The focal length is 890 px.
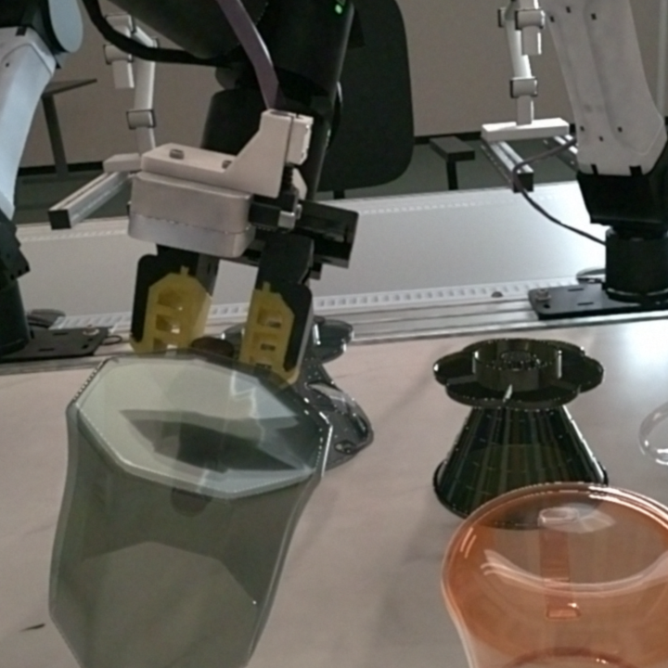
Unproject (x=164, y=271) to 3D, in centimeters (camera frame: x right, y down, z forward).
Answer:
(-7.2, -2.7, 38.5)

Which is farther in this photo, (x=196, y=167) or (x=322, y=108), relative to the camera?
(x=322, y=108)

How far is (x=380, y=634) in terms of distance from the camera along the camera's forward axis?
1.396ft

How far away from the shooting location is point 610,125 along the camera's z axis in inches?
27.70

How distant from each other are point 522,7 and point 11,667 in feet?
4.336

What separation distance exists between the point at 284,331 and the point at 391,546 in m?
0.167

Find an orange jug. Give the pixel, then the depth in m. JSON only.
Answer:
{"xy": [615, 579], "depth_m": 0.304}

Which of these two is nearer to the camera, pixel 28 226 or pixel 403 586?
pixel 403 586

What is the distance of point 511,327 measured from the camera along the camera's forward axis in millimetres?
797

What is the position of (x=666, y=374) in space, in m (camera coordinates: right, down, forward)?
(0.254, 0.031, 0.670)

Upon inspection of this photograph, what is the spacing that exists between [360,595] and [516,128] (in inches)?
48.88

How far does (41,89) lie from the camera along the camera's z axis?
907 mm

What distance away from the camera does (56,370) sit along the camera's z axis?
0.821 m

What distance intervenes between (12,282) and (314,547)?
487 millimetres

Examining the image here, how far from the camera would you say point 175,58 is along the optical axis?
1.293 ft

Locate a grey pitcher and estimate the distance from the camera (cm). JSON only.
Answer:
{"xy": [204, 463], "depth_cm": 29.3}

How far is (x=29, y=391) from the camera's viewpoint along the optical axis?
0.763 meters

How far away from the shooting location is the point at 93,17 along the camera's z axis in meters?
0.369

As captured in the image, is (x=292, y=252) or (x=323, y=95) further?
(x=323, y=95)

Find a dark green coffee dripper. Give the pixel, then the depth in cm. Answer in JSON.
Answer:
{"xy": [501, 373], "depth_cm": 49.3}
